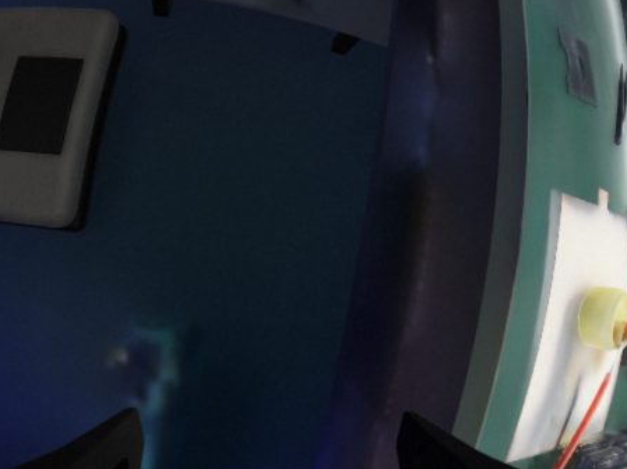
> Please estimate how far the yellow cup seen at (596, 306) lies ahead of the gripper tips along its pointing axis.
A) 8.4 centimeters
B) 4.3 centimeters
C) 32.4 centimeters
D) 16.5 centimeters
D) 16.5 centimeters
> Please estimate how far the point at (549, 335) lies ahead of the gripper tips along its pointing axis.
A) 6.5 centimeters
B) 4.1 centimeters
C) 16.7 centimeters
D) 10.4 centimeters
C) 16.7 centimeters
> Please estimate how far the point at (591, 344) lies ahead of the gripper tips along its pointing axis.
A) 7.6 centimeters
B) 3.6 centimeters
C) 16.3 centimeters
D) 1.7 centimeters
C) 16.3 centimeters
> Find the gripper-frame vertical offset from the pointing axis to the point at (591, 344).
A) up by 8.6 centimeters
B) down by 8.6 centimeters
B) down by 8.6 centimeters
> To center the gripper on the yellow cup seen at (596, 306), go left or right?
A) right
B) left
A) right
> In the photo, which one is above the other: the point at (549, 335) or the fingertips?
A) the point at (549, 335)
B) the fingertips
A) the point at (549, 335)
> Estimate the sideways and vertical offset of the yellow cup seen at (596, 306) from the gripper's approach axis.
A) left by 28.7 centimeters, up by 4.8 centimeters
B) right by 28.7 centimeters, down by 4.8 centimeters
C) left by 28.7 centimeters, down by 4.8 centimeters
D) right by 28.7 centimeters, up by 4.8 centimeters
B) right by 28.7 centimeters, down by 4.8 centimeters
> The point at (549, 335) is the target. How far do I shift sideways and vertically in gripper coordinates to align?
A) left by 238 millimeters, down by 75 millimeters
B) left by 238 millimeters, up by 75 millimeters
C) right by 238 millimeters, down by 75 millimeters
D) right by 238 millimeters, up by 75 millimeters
C) right by 238 millimeters, down by 75 millimeters
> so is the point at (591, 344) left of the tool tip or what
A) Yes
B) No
B) No
